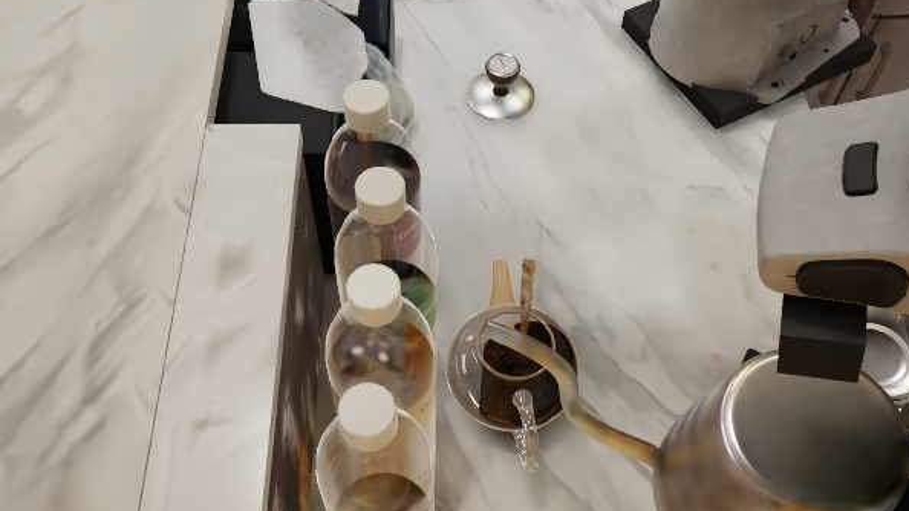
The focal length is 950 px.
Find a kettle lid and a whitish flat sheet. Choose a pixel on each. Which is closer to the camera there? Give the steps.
Kettle lid: at (498, 81), depth ≈ 95.9 cm
Whitish flat sheet: at (326, 49), depth ≈ 79.4 cm
Compare the depths: 79.4 < 95.9
Answer: whitish flat sheet
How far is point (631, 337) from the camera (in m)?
0.835
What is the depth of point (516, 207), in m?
0.919
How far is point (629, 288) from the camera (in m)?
0.864
